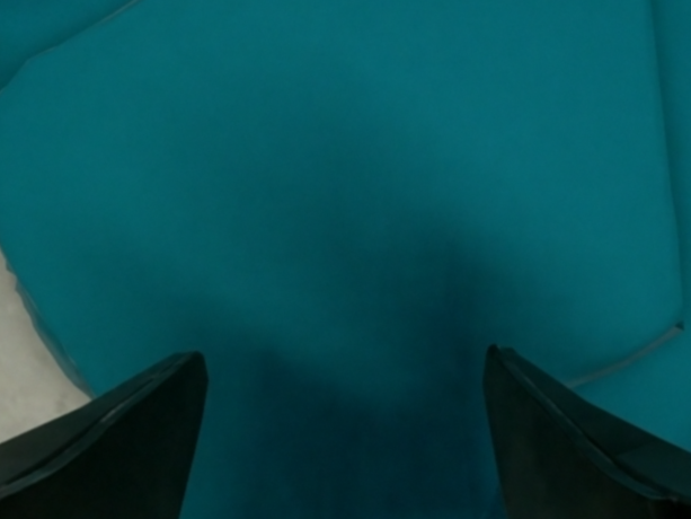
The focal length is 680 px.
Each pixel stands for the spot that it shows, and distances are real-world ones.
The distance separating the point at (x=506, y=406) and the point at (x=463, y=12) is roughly 11 cm.
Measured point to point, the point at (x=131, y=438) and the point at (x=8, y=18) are 15 cm apart.
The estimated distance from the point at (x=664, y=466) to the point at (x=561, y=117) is 13 cm.
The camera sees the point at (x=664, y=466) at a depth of 8 cm.
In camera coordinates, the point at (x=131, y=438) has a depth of 11 cm.
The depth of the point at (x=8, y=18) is 20 cm.
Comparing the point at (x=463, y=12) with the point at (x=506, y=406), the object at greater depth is the point at (x=463, y=12).
